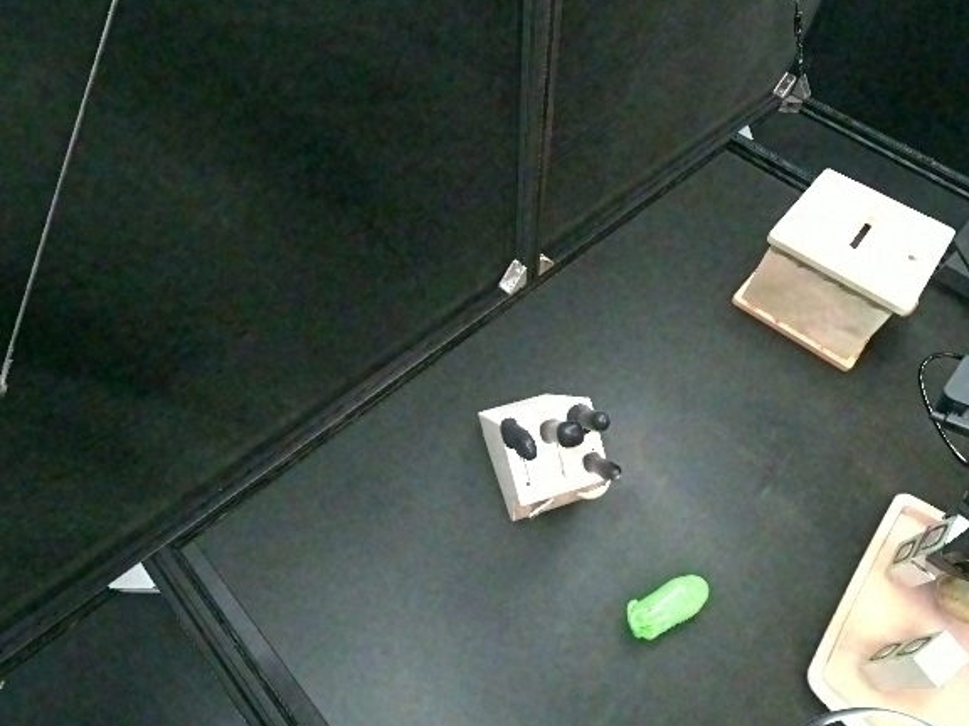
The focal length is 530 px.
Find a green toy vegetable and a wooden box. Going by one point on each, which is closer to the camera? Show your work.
Green toy vegetable: at (655, 605), depth ≈ 42.2 cm
Wooden box: at (873, 259), depth ≈ 52.7 cm
Compare the depths: 42.2 < 52.7
Closer to the camera: green toy vegetable
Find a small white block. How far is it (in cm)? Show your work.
Position in the image: (931, 652)
Edges: (900, 683), (953, 639)
Apparent span = √((953 − 900)² + (683 − 639)²) = 69 px
Actual span ≈ 5.0 cm
Distance = focal length × actual span / apparent span = 530 × 5.0 / 69 = 38.4 cm
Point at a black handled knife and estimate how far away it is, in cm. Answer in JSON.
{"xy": [520, 436], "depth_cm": 33.4}
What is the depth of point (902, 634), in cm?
44.5
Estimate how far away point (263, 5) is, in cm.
26.2
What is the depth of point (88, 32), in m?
0.222
